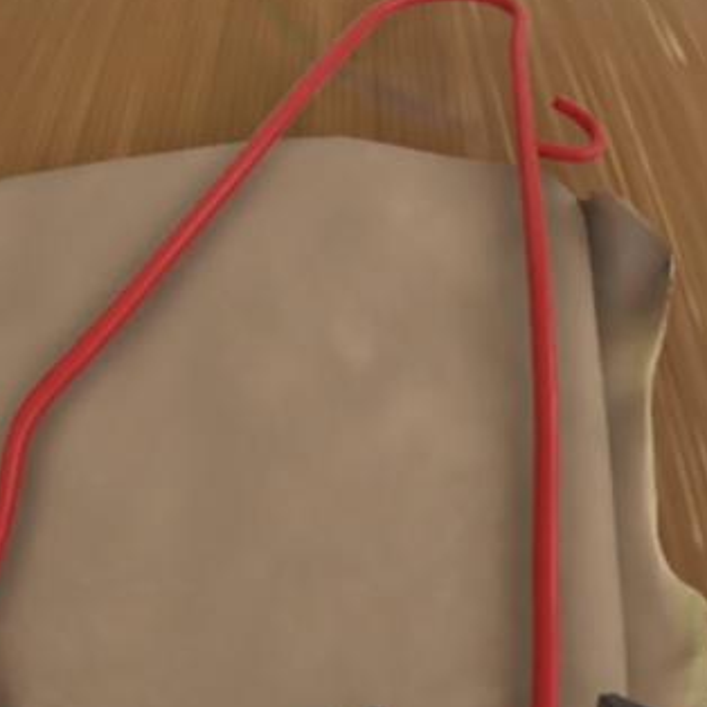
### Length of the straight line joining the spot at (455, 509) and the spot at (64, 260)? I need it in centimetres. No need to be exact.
~12 cm

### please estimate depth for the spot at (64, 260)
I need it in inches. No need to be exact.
~6 in

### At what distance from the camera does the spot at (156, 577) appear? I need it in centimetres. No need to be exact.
~13 cm

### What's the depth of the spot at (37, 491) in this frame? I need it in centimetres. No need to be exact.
~14 cm

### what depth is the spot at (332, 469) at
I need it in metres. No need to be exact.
~0.14 m

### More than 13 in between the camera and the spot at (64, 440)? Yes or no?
No

